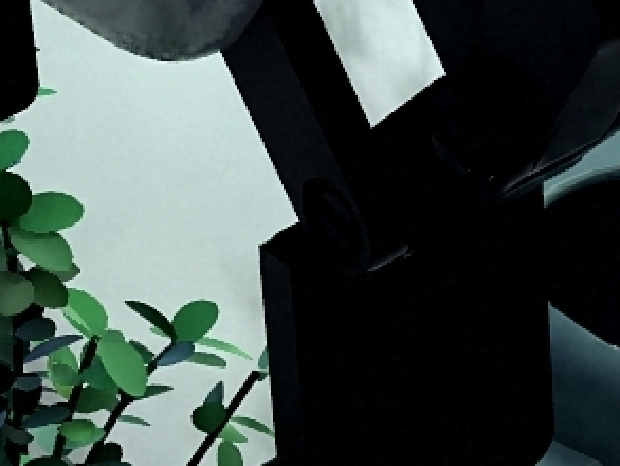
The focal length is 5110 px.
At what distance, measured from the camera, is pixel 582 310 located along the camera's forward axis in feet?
2.245

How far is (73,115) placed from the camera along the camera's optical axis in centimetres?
101.1

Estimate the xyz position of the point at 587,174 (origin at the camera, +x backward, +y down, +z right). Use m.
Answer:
(-0.637, -0.007, 0.035)

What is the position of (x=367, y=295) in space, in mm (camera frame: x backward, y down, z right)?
(-504, 6, 6)

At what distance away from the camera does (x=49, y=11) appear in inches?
41.27

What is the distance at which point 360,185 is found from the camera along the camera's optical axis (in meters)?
0.487

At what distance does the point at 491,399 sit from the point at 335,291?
0.073ft

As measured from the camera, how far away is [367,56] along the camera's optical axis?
40.87 inches

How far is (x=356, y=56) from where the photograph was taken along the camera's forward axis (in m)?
1.038

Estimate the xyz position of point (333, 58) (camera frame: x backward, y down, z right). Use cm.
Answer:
(-48.8, -1.7, 0.2)

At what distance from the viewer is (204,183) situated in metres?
0.990

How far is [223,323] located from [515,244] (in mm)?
441

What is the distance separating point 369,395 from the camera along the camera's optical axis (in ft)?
1.679

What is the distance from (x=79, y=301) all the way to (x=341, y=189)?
0.235 meters

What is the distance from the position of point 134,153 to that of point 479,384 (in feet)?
1.611

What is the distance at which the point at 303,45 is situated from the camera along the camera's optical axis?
0.486 m
